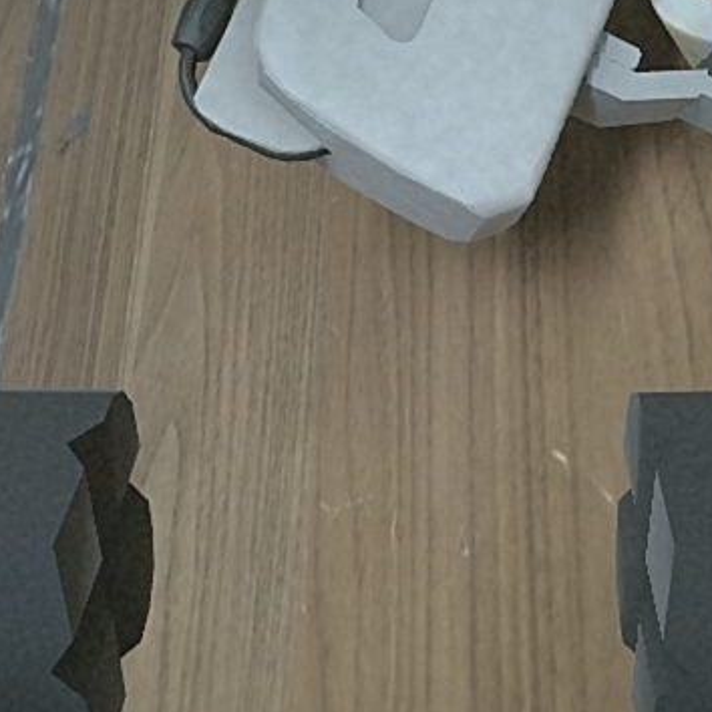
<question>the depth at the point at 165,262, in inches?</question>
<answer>Around 18.0 in</answer>
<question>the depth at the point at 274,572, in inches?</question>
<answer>Around 14.8 in</answer>
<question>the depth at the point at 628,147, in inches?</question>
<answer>Around 14.1 in</answer>
